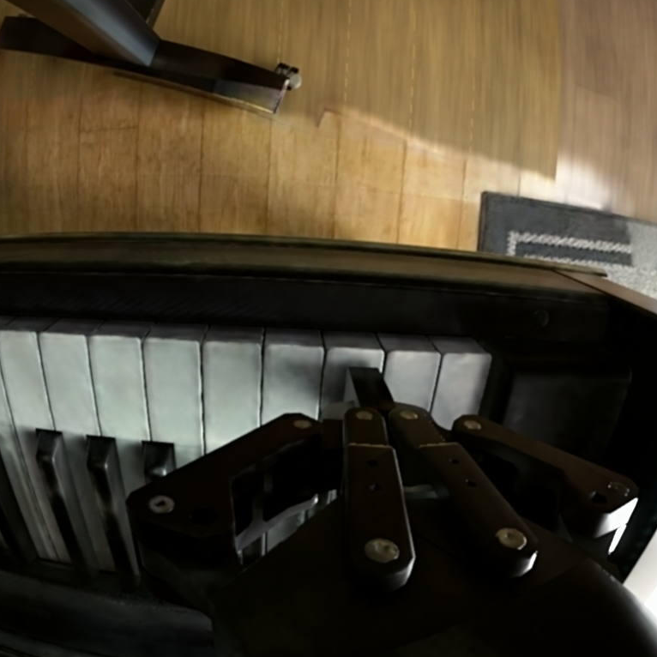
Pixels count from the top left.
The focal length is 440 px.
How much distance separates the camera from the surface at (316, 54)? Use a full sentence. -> The distance between the camera and the surface at (316, 54) comes out to 0.782m.
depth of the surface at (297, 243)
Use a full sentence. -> Seen from the camera, the surface at (297, 243) lies at a depth of 0.235m.
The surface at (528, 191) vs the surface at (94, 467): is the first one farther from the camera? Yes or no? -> Yes
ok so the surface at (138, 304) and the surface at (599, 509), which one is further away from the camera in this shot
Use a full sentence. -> In this photo, of the surface at (138, 304) and the surface at (599, 509), the more distant one is the surface at (138, 304).
